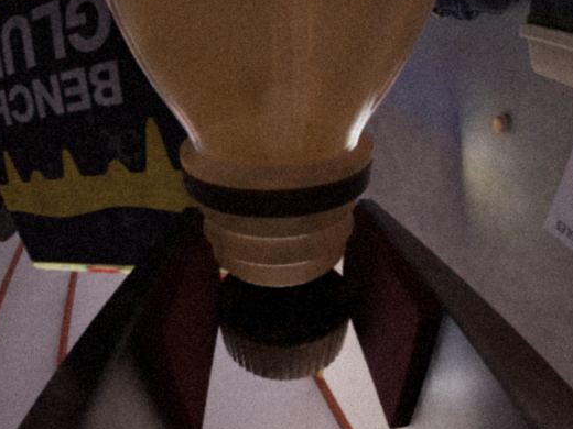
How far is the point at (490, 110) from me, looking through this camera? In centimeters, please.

Roughly 55.1 centimeters

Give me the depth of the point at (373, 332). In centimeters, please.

Roughly 5.4 centimeters

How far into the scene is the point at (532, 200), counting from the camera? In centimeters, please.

Roughly 50.1 centimeters

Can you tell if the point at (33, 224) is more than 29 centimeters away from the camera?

No

